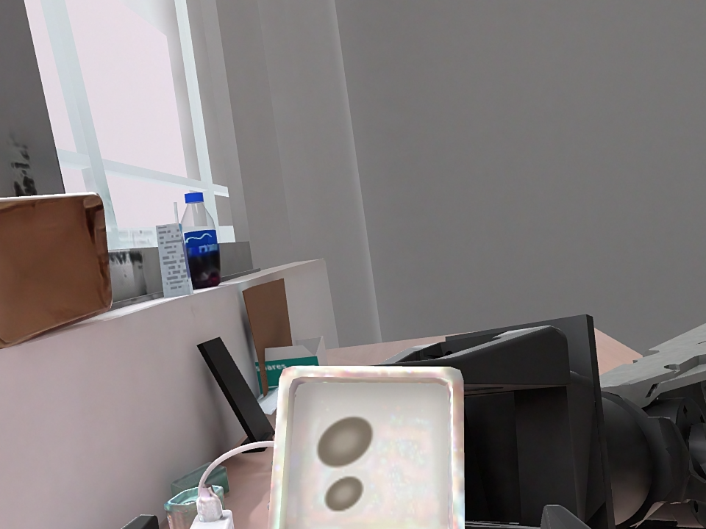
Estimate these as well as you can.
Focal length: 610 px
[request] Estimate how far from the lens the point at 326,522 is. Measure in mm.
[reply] Depth: 133 mm.
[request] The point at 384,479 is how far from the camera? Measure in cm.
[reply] Somewhere near 14 cm.
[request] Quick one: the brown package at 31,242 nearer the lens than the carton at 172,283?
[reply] yes
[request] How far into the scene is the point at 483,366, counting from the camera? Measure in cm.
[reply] Close to 19 cm.
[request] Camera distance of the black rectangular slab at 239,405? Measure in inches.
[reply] Roughly 33 in.
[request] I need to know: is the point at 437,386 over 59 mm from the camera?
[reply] yes
